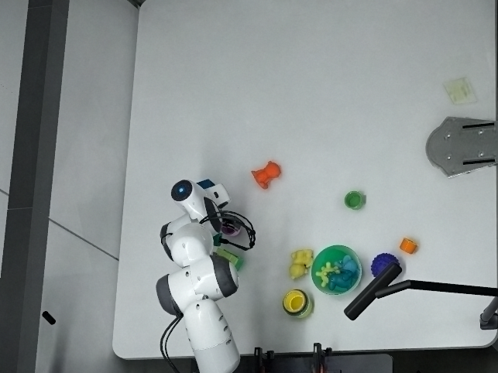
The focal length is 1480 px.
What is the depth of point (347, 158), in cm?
449.6
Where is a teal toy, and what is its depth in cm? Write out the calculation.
Pixel: (346, 278)
Edge pixels: (328, 280), (352, 279)
Size in pixels = √((352 − 328)² + (280 − 279)²) = 24 px
True size ≈ 6.9 cm
Distance from the camera = focal length × true size / size in pixels = 1480 × 6.9 / 24 = 425.5 cm
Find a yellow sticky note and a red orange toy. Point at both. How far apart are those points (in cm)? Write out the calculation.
Yellow sticky note: pixel (460, 88), depth ≈ 443.4 cm
Red orange toy: pixel (261, 179), depth ≈ 452.6 cm
Offset in the image plane ≈ 65.8 cm
Depth offset = 452.6 − 443.4 = 9.2 cm
Straight-line distance = √(offset in the image plane² + depth offset²) = √(65.8² + 9.2²) = 66.4 cm
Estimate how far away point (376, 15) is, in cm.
460.4
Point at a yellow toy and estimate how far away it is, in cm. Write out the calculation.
Pixel: (298, 255)
Edge pixels: (298, 250), (302, 276)
Size in pixels = √((302 − 298)² + (276 − 250)²) = 26 px
True size ≈ 7.9 cm
Distance from the camera = focal length × true size / size in pixels = 1480 × 7.9 / 26 = 449.7 cm
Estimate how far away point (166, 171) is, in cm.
469.4
